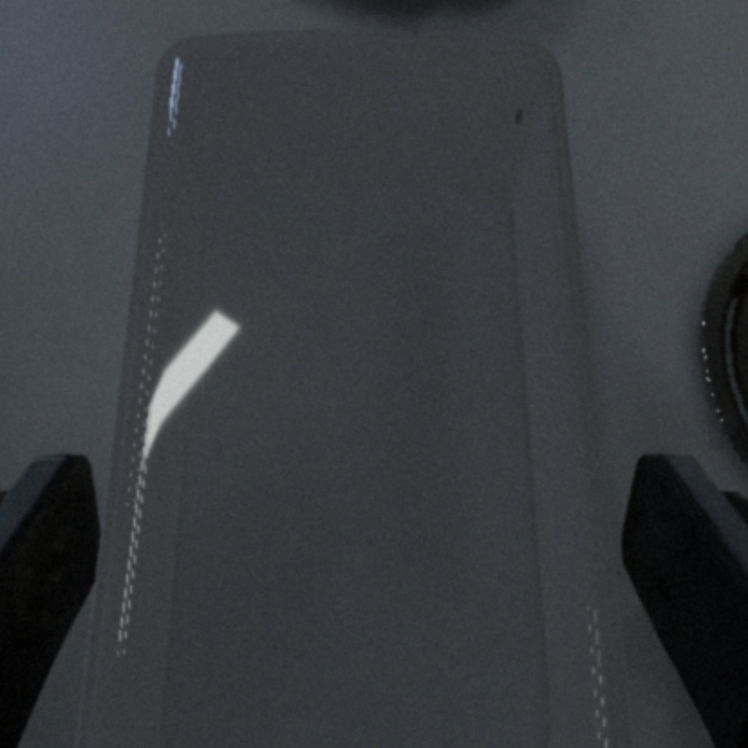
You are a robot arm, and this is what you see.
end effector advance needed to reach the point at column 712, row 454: 1.7 inches
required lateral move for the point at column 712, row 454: Right
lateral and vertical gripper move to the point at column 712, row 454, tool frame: 3.3 inches to the right; 1.1 inches down
